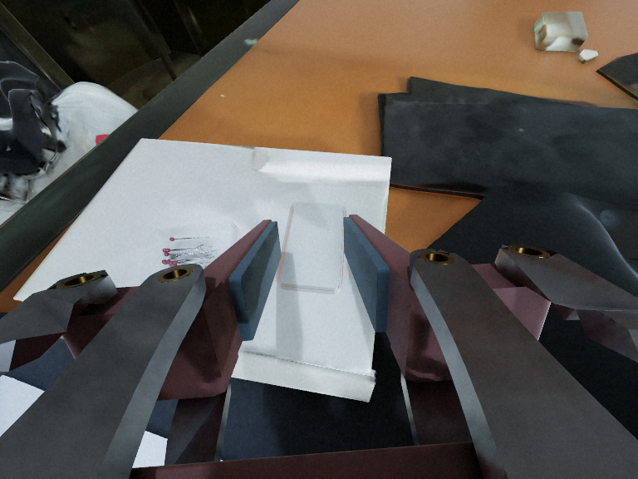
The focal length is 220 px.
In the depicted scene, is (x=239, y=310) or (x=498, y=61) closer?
(x=239, y=310)

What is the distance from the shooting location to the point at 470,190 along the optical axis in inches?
8.48

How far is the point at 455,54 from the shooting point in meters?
0.363

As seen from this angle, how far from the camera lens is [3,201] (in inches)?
12.66

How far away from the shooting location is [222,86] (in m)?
0.329

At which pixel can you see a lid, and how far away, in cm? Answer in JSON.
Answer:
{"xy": [316, 229], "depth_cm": 12.2}

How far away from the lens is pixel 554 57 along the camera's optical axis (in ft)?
1.155

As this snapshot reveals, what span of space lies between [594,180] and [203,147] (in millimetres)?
376

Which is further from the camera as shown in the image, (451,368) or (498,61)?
(498,61)

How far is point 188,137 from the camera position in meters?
0.272

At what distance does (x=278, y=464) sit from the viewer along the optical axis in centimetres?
1.8

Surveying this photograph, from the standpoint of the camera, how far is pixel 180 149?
0.175 meters

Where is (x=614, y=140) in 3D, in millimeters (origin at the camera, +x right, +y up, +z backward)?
(342, 114, -249)

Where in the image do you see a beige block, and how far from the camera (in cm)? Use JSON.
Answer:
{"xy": [562, 31], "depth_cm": 35.2}

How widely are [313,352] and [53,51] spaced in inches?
37.57

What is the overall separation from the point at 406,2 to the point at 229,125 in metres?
0.533

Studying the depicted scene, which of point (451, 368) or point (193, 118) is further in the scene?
point (193, 118)

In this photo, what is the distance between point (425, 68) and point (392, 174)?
0.251 m

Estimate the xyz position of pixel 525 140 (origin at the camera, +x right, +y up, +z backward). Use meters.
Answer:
(0.238, 0.113, -0.248)
